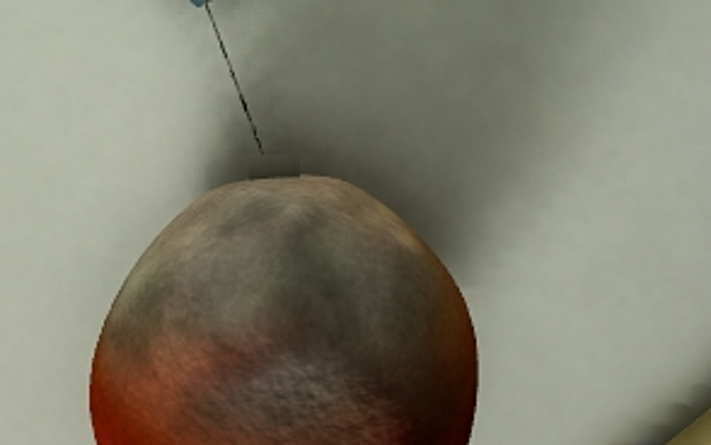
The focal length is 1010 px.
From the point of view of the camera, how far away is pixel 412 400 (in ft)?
0.58

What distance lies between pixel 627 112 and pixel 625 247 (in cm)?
3.2

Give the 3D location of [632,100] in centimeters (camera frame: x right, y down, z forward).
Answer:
(6.2, -2.7, 22.8)

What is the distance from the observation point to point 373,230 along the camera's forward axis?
0.19 metres

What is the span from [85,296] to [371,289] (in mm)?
88

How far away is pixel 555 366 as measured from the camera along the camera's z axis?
0.25 metres

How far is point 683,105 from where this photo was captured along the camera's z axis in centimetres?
22.9

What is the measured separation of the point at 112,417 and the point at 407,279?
59 mm

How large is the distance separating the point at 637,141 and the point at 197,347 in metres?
0.11

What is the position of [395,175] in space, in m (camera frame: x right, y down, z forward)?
(0.009, -0.011, 0.231)

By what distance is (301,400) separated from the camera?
0.17 metres

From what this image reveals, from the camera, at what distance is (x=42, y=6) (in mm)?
212

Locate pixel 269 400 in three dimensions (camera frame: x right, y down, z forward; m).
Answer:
(-0.014, 0.029, 0.169)

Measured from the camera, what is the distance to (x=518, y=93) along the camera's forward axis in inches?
8.88

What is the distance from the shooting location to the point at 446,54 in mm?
222

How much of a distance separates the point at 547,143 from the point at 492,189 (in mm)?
16

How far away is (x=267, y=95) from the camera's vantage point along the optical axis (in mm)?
222
